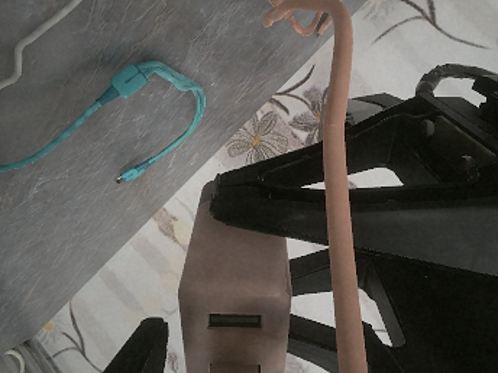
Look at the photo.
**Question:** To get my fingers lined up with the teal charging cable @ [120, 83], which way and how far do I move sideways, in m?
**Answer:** Something like 0.084 m left.

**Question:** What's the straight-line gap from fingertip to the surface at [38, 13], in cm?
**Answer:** About 16.2 cm.

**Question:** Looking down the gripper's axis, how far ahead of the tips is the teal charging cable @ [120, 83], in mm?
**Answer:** 155 mm from the fingertips.

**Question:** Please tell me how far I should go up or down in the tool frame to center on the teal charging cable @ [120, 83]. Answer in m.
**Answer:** Shift 0.022 m up.

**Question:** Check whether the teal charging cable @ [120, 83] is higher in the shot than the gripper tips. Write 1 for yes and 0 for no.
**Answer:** 1.

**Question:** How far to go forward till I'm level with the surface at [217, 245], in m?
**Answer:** The surface at [217, 245] is 0.009 m ahead.

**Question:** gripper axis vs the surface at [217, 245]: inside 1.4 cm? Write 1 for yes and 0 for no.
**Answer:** 0

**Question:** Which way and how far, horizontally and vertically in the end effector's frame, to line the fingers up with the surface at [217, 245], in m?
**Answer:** The gripper should go 0.010 m left and 0.025 m up.

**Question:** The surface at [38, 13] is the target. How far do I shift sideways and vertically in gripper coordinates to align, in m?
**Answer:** To center the surface at [38, 13] on the tool axis, the gripper moves 0.098 m left and 0.068 m up.

